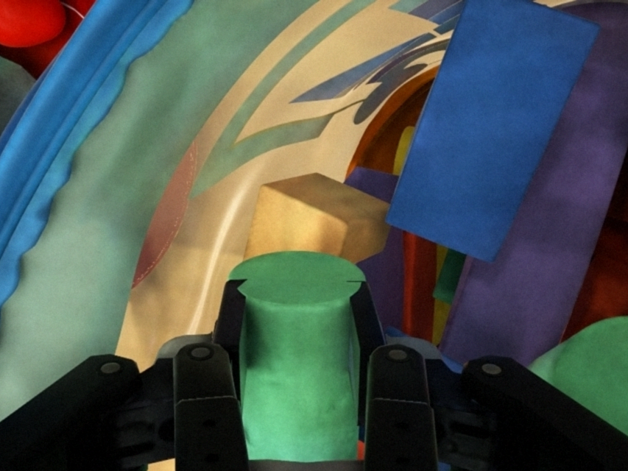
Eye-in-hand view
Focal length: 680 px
<question>Which way must you shift to be aligned with the blue block at pixel (487, 115): left or right?</question>
<answer>right</answer>
<question>How much farther forward along the gripper's axis is the blue block at pixel (487, 115) than the fingertips, in cm?</question>
<answer>about 2.3 centimetres</answer>
